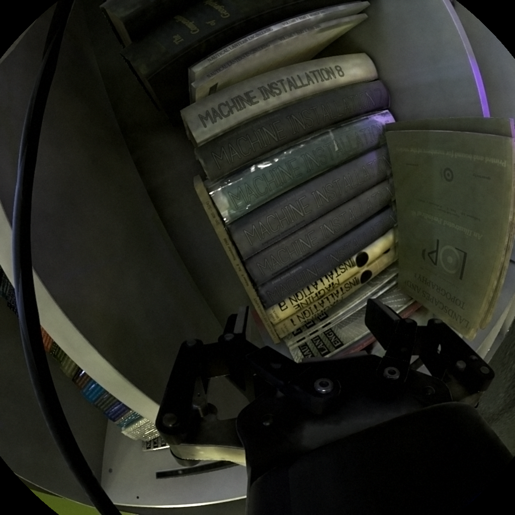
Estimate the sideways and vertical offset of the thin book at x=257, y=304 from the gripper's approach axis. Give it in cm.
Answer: The gripper should go 4.1 cm left and 3.9 cm down.
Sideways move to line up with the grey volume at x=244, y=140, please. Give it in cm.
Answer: It comes to 5.2 cm left.
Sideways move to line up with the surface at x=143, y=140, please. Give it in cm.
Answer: It comes to 23.3 cm left.
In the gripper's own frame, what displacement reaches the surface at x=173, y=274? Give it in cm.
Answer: In the gripper's own frame, the offset from the fingertips to the surface at x=173, y=274 is 16.5 cm left, 1.7 cm down and 14.1 cm forward.
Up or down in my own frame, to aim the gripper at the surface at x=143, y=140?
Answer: For pointing at the surface at x=143, y=140, the required vertical shift in the end effector's frame is up.
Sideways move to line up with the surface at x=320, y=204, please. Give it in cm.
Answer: It comes to 2.8 cm right.
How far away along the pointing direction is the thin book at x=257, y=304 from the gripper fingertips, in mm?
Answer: About 96 mm.
